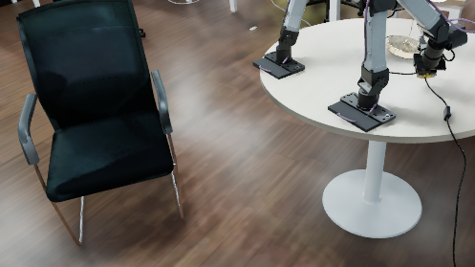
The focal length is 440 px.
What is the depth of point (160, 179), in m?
2.414
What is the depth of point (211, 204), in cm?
222.9
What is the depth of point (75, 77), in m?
1.969
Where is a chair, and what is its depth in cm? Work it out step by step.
Pixel: (98, 46)
Edge pixels: (61, 0), (112, 189)
Apparent size = √((112 − 61)² + (189 − 0)²) = 196 px
True size ≈ 86.5 cm
Distance from the camera = focal length × true size ÷ apparent size = 440 × 86.5 ÷ 196 = 194.2 cm
